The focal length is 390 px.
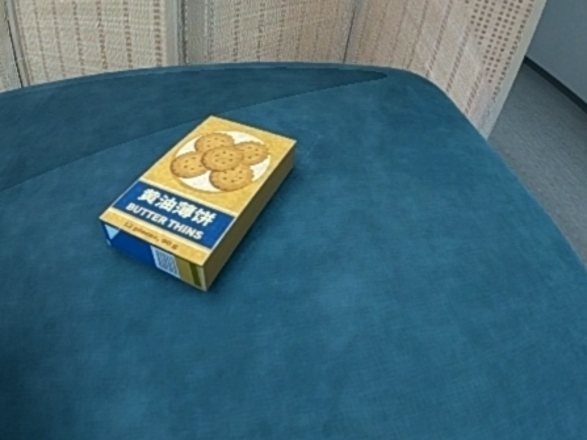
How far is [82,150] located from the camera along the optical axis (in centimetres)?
34.2

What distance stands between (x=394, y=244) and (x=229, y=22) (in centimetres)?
48.0

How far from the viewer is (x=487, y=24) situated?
845mm

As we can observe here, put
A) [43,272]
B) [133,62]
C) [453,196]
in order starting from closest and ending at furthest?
[43,272] < [453,196] < [133,62]

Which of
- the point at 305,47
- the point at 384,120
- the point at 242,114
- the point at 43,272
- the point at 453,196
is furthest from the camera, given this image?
the point at 305,47

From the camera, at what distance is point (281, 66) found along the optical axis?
1.665ft

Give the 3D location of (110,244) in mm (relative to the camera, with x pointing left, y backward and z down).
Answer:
(134, -263, 17)

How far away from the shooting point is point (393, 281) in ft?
0.884

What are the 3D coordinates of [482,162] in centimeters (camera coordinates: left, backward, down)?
(-21.3, -40.1, -6.8)

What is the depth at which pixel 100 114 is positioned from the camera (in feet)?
1.275

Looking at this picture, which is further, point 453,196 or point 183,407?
point 453,196

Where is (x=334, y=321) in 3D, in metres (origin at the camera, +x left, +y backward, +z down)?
(-0.026, -0.242, 0.065)

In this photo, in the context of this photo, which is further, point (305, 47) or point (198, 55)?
point (305, 47)

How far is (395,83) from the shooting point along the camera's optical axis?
1.702 feet

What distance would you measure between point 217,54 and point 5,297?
19.81 inches

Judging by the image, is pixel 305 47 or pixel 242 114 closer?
pixel 242 114

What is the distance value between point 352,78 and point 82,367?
467 mm

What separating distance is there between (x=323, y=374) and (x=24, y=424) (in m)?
0.185

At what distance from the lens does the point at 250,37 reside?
2.085 ft

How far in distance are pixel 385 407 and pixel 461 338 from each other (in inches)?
3.06

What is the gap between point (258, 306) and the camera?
0.244 m

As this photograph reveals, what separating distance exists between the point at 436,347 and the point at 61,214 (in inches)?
11.94

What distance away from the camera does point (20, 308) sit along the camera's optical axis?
0.718 ft
